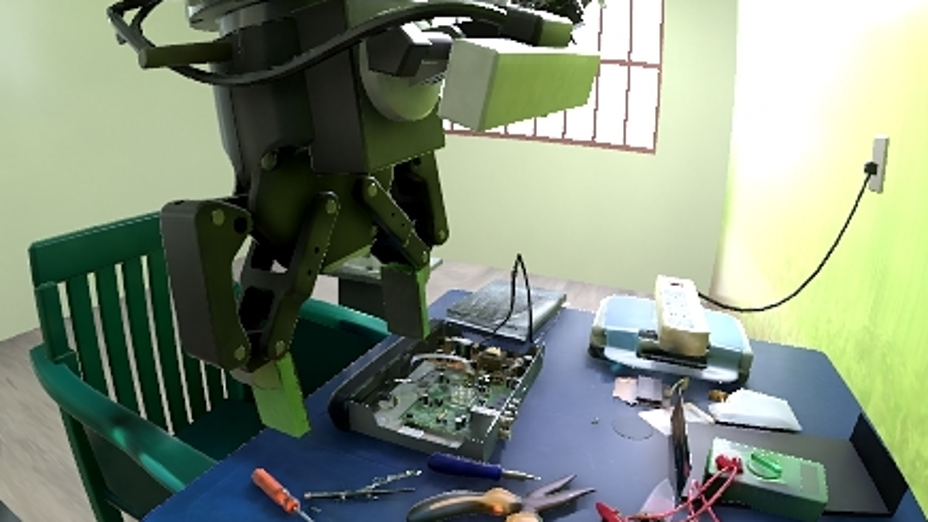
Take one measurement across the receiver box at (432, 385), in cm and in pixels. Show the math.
Physical span ≈ 18.1 cm
Edge pixels: (361, 368), (520, 406)
Span in the image = √((520 - 361)² + (406 - 368)²) = 163 px
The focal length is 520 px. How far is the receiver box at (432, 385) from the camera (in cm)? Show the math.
Distance = focal length · physical span / span in the image = 520 · 18.1 / 163 = 57.7 cm
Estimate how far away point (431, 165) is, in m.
0.261
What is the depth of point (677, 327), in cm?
62.5
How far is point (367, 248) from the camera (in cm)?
23.1
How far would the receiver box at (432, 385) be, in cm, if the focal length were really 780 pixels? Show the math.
Distance = focal length · physical span / span in the image = 780 · 18.1 / 163 = 86.6 cm
